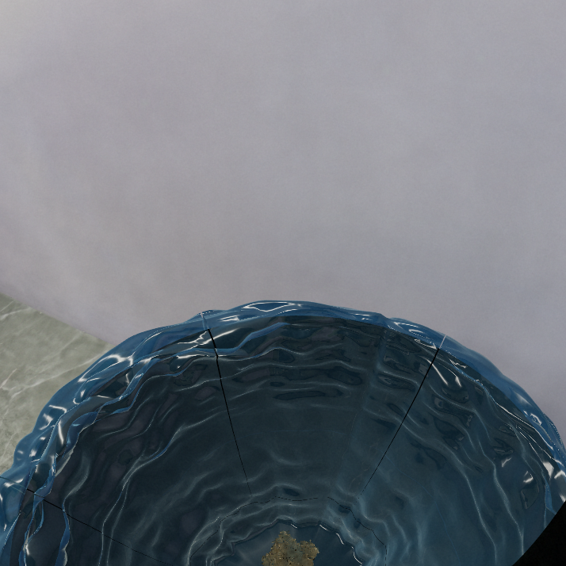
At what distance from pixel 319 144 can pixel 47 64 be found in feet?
0.866

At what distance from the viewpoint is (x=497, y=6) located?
13.0cm

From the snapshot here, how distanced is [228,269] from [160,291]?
4.20 inches

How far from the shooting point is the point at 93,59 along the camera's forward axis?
234 mm

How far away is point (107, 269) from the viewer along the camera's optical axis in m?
0.405

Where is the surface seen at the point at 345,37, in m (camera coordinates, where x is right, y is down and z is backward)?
(0.035, -0.139, -0.175)

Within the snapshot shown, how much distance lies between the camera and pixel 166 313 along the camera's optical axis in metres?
0.407

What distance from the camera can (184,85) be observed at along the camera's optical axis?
0.749 ft

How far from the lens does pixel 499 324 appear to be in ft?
0.793

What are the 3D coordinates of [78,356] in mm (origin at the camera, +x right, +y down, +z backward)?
(-315, 106, -499)

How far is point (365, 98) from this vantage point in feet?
0.635

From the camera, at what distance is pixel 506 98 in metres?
0.158

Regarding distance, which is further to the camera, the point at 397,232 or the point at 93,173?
the point at 93,173

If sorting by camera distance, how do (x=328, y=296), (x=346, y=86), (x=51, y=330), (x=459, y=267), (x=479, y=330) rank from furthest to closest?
(x=51, y=330) > (x=328, y=296) > (x=479, y=330) > (x=459, y=267) > (x=346, y=86)

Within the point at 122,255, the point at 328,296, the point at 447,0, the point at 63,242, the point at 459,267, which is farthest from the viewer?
the point at 63,242

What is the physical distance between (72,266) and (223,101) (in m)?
0.338

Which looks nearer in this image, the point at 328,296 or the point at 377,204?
the point at 377,204

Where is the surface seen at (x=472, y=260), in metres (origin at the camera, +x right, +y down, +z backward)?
(0.126, -0.018, -0.225)

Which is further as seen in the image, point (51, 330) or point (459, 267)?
point (51, 330)

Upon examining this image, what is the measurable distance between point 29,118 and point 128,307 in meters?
0.259

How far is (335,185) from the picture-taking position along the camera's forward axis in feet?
0.775

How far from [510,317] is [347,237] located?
134 millimetres

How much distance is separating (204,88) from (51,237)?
329 millimetres
